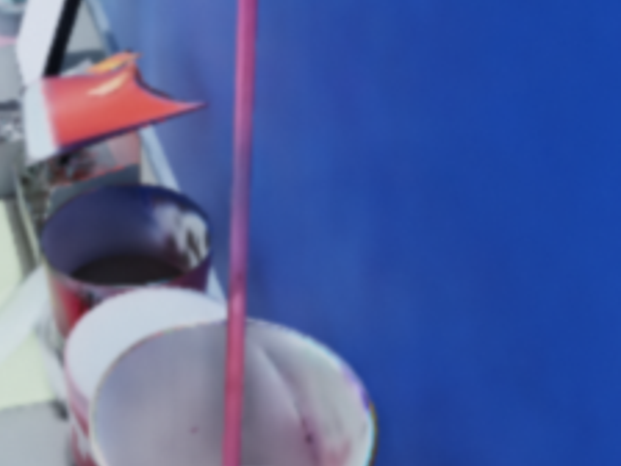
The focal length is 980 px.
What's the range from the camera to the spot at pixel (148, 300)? Approximately 33.2 cm
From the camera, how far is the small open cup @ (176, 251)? Approximately 39.9 cm
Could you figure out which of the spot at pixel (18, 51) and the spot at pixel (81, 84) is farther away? The spot at pixel (18, 51)
